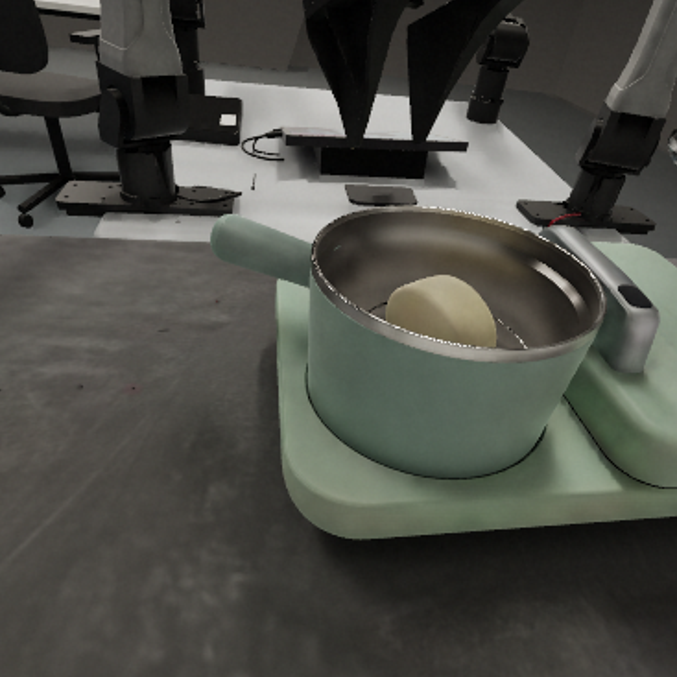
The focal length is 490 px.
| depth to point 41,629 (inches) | 9.1 |
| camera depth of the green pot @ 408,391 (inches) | 8.9 |
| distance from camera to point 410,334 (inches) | 8.2 |
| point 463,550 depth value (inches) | 11.0 |
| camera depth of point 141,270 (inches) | 20.2 |
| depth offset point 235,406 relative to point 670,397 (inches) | 3.6 |
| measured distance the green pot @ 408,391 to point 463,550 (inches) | 4.8 |
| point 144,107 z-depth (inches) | 21.4 |
